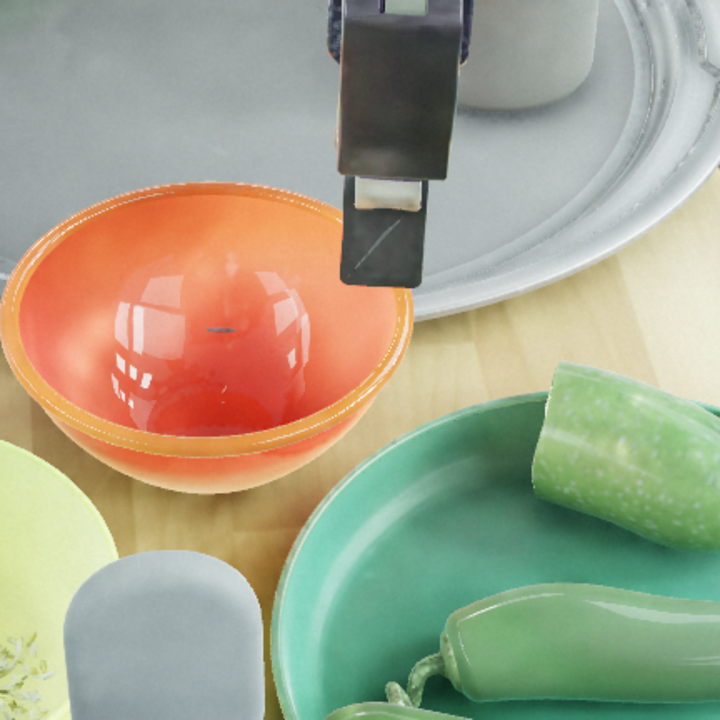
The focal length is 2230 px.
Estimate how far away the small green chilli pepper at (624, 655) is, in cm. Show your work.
Actual size ≈ 2.9 cm
Edge pixels: (623, 590), (625, 701)
Size in the image = √((625 - 623)² + (701 - 590)²) = 111 px
Depth = focal length · actual size / size in the image = 2230 · 2.9 / 111 = 58.3 cm
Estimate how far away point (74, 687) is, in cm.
44.6
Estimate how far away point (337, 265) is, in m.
0.655
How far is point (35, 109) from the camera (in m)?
0.753
